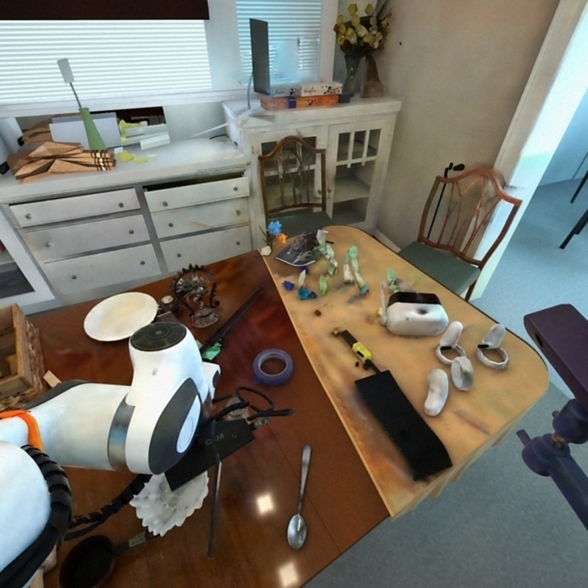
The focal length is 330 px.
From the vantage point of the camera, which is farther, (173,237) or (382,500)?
(173,237)

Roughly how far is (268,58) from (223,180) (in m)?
0.69

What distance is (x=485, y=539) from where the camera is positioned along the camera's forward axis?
1.27 m

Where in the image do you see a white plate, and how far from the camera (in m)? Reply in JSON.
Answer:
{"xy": [124, 323], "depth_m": 1.061}

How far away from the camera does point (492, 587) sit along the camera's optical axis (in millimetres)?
1170

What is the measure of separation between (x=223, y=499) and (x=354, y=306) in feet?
2.27

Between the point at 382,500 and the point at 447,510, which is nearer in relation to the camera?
the point at 382,500

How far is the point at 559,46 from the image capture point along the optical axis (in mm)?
1332

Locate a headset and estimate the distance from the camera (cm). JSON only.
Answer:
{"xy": [414, 317], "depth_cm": 98.7}

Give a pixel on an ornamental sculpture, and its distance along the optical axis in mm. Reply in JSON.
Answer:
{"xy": [206, 313], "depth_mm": 1049}

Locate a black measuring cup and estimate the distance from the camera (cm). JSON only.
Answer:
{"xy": [86, 571], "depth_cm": 60.3}

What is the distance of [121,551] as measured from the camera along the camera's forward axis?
0.60 m

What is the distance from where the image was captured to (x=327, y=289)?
1.19 m

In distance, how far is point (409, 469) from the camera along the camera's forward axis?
739 mm

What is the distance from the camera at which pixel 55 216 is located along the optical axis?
1.85 metres

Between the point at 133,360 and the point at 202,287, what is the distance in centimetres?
61.1

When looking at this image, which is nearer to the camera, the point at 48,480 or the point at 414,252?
the point at 48,480

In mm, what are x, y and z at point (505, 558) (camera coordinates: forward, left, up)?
(1230, -788, -989)

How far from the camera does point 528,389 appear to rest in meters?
0.90

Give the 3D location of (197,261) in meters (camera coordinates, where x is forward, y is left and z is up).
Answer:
(2.395, 0.700, 0.235)

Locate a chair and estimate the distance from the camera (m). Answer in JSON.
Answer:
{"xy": [292, 227], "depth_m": 2.152}

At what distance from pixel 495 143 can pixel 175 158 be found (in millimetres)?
1786
